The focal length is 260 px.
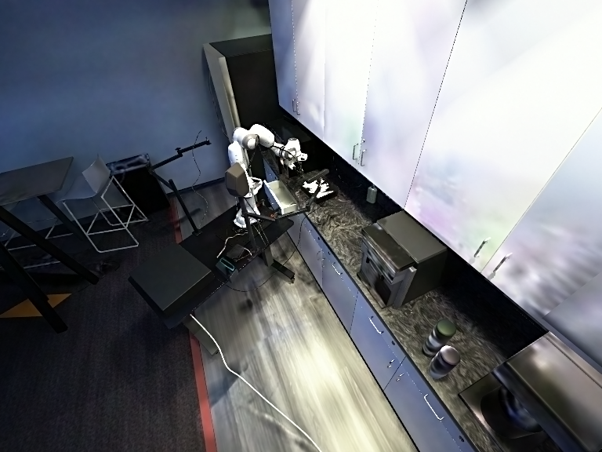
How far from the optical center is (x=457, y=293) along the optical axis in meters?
1.509

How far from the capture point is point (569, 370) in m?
0.825

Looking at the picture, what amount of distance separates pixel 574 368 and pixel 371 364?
1.258 m

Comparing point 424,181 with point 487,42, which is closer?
point 487,42

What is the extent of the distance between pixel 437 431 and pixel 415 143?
1440mm

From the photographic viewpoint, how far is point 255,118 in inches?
103.38

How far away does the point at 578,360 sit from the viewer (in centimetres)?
84.3

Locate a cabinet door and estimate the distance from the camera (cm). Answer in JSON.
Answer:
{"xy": [342, 109], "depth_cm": 161.0}

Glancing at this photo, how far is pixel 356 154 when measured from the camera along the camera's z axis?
163.9 cm

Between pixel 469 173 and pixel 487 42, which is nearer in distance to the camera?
pixel 487 42

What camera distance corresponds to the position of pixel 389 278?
127.7 cm

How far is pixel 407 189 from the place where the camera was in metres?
1.308

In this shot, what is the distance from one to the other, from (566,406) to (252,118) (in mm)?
2788

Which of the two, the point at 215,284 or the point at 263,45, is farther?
the point at 263,45

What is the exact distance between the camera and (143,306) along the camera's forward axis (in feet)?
8.255

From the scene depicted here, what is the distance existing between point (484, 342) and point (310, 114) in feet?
6.176

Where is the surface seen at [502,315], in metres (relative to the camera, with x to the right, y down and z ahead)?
(1.104, 0.491, 1.400)

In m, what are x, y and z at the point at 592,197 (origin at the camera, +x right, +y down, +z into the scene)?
(0.773, -0.076, 0.677)
